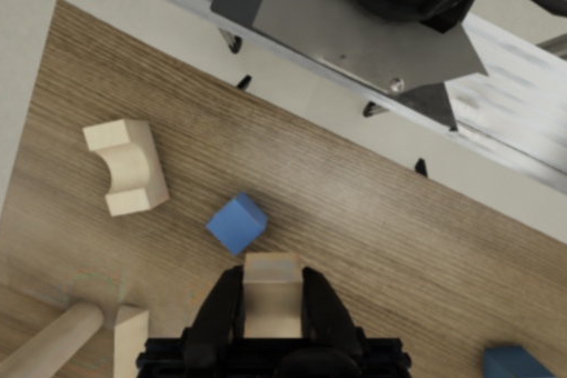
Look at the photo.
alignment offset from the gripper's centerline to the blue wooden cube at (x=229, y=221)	left by 29 mm, then up by 17 mm
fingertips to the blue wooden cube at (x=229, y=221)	54 mm
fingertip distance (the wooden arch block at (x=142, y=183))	111 mm
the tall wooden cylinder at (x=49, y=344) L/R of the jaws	left
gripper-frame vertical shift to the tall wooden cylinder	down by 68 mm
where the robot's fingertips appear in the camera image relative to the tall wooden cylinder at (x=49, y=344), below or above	above
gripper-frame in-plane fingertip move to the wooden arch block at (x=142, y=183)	left by 90 mm, then up by 41 mm
